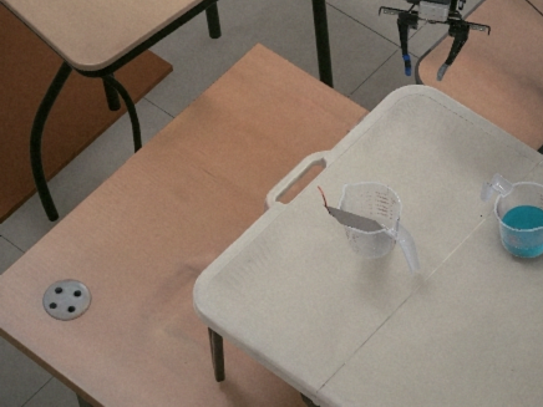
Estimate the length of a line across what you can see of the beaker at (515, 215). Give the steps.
Real size ≈ 10.5 cm
Opposite edges: (507, 250), (524, 181)
Apparent size = √((524 − 507)² + (250 − 181)²) = 71 px
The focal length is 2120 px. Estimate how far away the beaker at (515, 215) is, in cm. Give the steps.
Distance from the camera = focal length × real size / apparent size = 2120 × 10.5 / 71 = 313.5 cm
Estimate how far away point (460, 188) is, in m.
3.243
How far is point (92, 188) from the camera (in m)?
4.504
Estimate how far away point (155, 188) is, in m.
3.558
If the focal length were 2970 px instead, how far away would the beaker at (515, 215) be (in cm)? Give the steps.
Distance from the camera = focal length × real size / apparent size = 2970 × 10.5 / 71 = 439.2 cm
